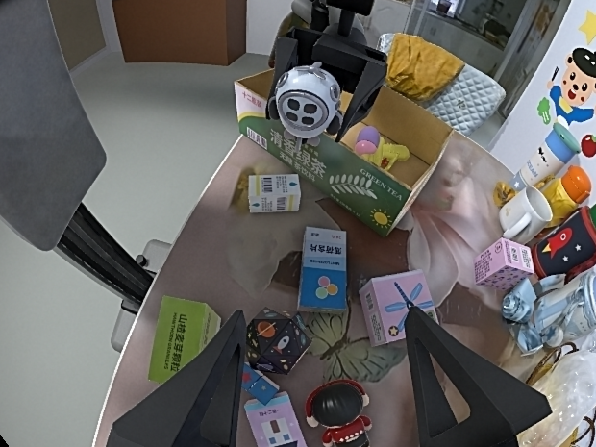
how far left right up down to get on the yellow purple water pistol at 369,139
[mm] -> Right: 96 mm; up: 2 mm.
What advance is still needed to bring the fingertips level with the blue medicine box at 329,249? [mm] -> 165 mm.
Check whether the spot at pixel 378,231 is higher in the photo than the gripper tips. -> Yes.
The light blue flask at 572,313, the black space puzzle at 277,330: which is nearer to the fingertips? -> The black space puzzle.
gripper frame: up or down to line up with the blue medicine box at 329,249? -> Down.
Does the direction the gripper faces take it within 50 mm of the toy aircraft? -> No.
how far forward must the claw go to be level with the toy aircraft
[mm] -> 107 mm.
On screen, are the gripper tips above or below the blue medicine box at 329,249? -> Below.
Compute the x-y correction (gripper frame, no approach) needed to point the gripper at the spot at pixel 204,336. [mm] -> Left: 98 mm; down: 94 mm.
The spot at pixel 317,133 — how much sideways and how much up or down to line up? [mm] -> Left: 0 mm; up: 54 mm.
